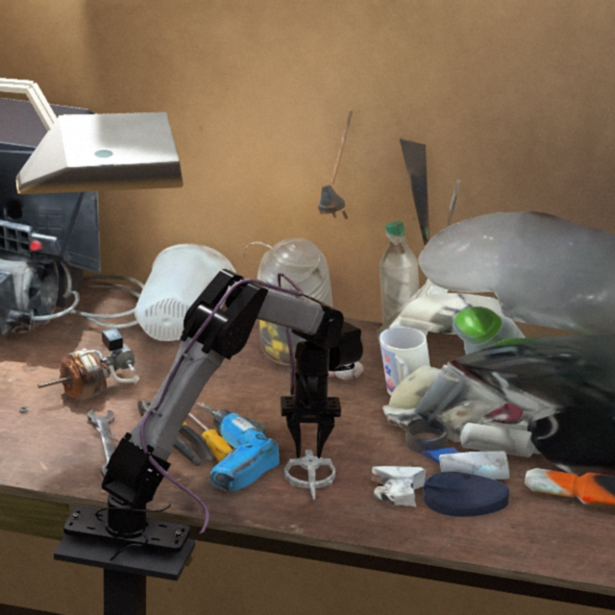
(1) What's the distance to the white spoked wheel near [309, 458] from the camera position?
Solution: ~14 ft
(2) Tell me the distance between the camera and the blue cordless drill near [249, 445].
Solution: ~14 ft
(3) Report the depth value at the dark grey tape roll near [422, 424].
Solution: ~14 ft
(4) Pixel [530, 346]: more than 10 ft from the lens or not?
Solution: yes
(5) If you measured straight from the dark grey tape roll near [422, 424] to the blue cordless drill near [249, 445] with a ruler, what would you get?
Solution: ~1 ft
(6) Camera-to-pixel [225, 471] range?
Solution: ~13 ft
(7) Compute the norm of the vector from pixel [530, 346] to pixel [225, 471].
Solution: ~2 ft
